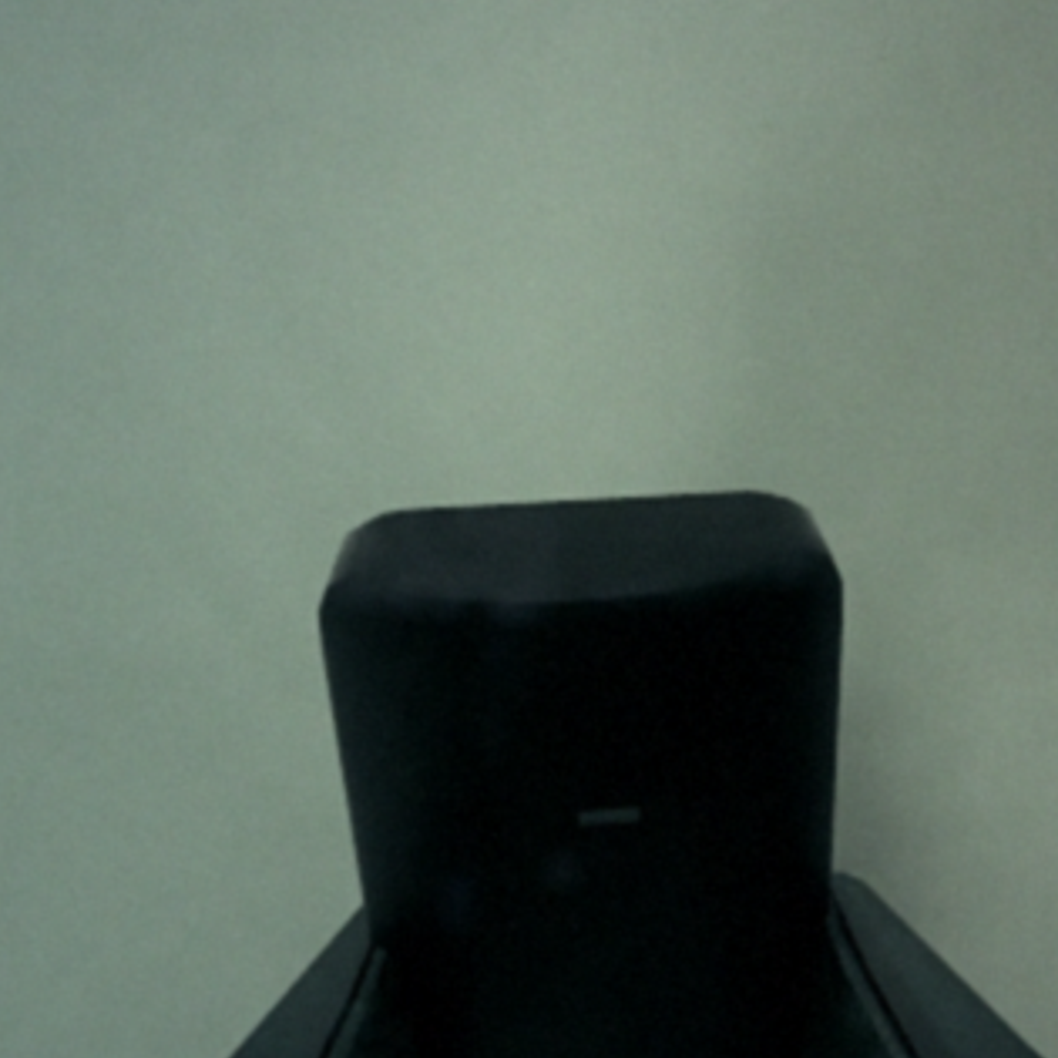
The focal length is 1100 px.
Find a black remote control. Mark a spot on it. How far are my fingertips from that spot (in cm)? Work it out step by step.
Where the fingertips would meet: pixel (604, 954), depth: about 9.2 cm
Black remote control: pixel (532, 680), depth: about 6.9 cm
Ahead = object depth - fingertip depth = 6.9 - 9.2 = -2.3 cm
Right of the fingertips: about -0.4 cm
Down from the fingertips: about -2.8 cm
Total distance = sqrt(ahead^2 + right^2 + down^2) = sqrt((-2.3)^2 + (-0.4)^2 + (-2.8)^2) = 3.6 cm
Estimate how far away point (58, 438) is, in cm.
15.4
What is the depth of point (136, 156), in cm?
15.0
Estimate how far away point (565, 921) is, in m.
0.077
